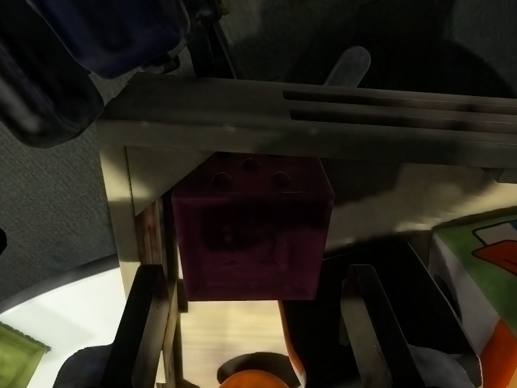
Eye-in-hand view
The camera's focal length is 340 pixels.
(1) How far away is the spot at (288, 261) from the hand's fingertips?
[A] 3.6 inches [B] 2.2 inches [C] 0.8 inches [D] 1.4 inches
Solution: C
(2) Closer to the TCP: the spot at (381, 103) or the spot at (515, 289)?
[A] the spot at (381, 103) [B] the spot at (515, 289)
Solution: A
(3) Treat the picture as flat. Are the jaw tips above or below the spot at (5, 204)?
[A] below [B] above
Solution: A
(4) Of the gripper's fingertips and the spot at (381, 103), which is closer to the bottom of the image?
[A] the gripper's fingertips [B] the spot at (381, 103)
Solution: A
